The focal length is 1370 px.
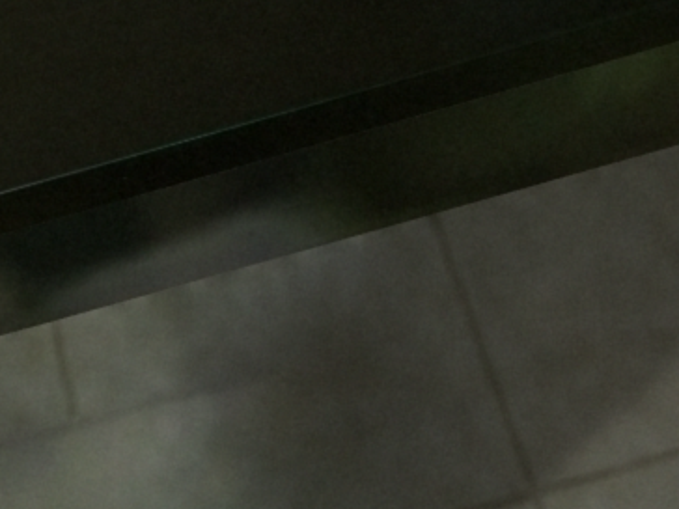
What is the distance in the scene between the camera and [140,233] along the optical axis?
0.34 m

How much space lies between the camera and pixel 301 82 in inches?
11.19

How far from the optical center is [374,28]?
0.29 metres

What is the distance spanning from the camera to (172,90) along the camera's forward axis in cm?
28.6

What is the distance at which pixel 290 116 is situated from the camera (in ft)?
0.93

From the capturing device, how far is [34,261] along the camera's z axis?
1.098 feet

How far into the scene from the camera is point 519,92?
0.33 metres
